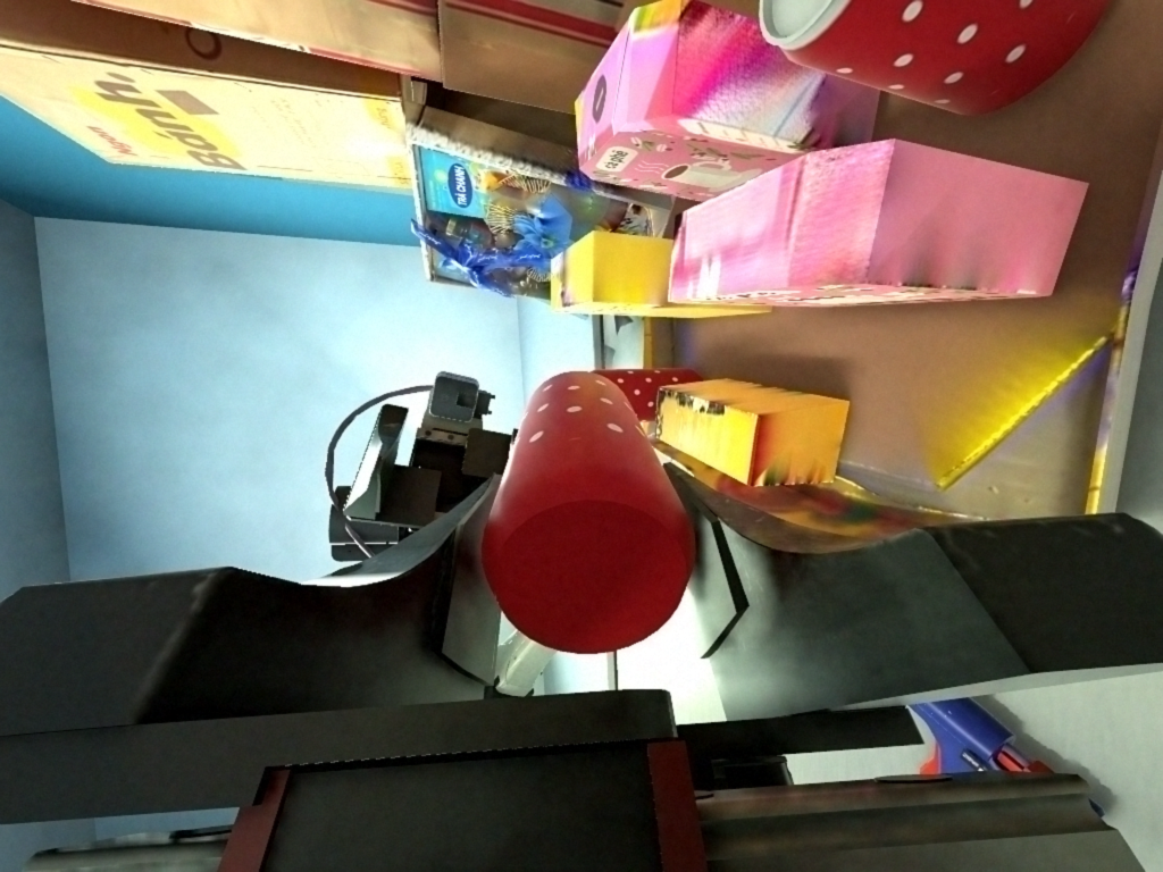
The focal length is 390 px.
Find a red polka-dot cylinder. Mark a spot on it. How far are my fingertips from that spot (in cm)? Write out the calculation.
Where the fingertips would meet: at (580, 467), depth ≈ 14.5 cm
Red polka-dot cylinder: at (600, 535), depth ≈ 9.2 cm
Ahead = object depth − fingertip depth = 9.2 − 14.5 = -5.3 cm
Right of the fingertips ≈ 0.5 cm
Down from the fingertips ≈ 1.2 cm
Total distance = √(ahead² + right² + down²) = √((-5.3)² + 0.5² + 1.2²) = 5.5 cm
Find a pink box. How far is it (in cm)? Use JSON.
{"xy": [905, 196], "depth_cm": 13.4}
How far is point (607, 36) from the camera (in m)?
0.36
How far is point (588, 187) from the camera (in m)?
0.49
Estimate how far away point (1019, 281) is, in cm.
16.7
